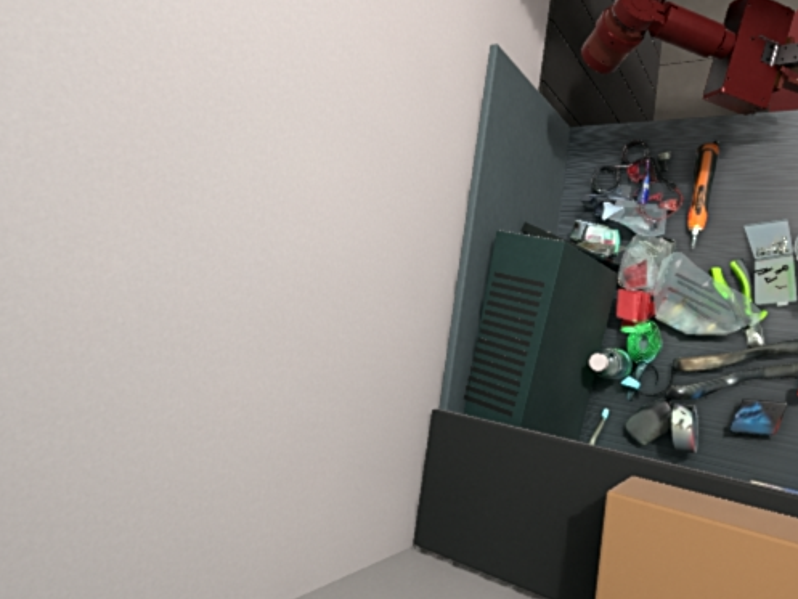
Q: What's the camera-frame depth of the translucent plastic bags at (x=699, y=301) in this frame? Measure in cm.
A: 90
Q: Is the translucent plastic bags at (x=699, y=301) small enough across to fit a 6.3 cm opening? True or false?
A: false
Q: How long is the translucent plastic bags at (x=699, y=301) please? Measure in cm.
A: 14
